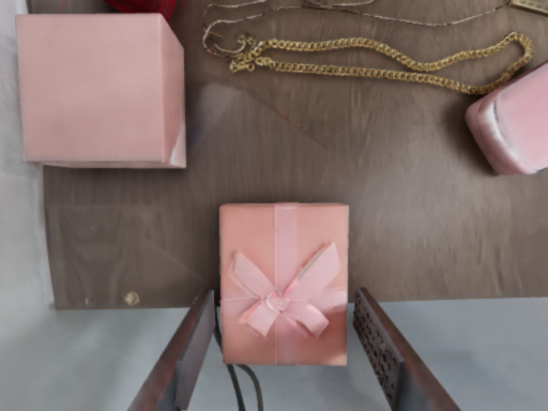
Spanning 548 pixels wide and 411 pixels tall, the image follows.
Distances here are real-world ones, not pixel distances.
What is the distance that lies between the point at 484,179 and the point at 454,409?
0.459 ft

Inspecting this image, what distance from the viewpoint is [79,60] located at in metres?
0.120

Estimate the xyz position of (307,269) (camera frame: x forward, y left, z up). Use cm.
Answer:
(13.2, -1.9, -3.5)

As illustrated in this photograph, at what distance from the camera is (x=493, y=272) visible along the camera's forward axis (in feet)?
0.520

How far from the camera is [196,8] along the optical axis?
0.487 ft

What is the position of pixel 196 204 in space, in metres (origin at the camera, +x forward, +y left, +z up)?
(0.155, 0.050, 0.000)

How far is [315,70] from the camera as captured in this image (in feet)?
0.484

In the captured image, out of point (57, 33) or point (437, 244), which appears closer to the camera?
point (57, 33)

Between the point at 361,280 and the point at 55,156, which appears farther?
the point at 361,280

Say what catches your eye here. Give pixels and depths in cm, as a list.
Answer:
- gold curb necklace (472, 55): 14.8 cm
- plain pink box lid (105, 66): 12.1 cm
- peach gift box (261, 258): 13.1 cm

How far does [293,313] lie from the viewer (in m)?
0.128

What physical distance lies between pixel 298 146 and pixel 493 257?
148mm

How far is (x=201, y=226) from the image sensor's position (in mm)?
156

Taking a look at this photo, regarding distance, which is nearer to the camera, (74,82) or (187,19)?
(74,82)

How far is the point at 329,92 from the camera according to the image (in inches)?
5.97

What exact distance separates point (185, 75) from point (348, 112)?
10.5 cm

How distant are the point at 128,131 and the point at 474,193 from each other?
20.9 cm

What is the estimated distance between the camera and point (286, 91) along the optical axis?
0.152 m
